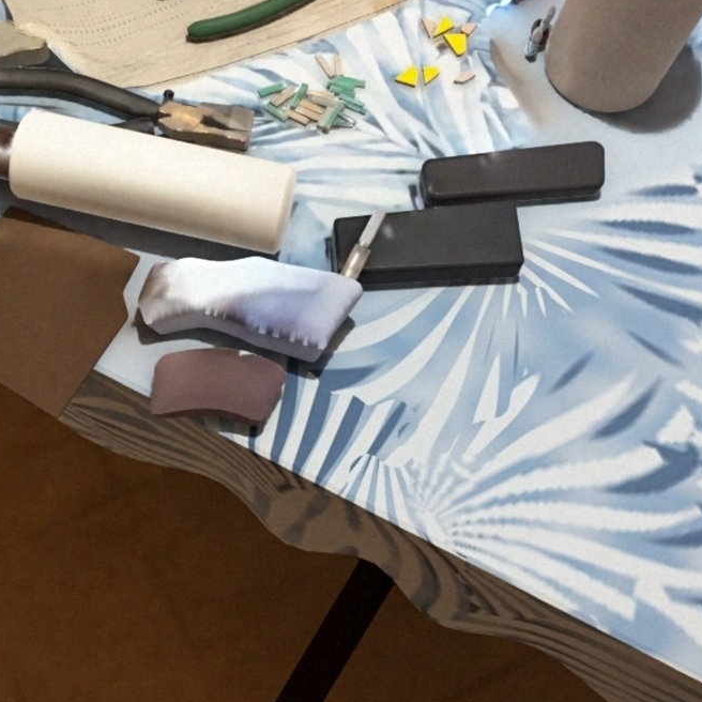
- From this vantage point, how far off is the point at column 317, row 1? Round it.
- about 90 centimeters
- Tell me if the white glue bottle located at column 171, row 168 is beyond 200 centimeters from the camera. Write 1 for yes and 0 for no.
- 0
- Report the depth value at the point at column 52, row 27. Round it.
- about 85 centimeters
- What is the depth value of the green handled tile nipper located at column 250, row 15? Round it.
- about 87 centimeters
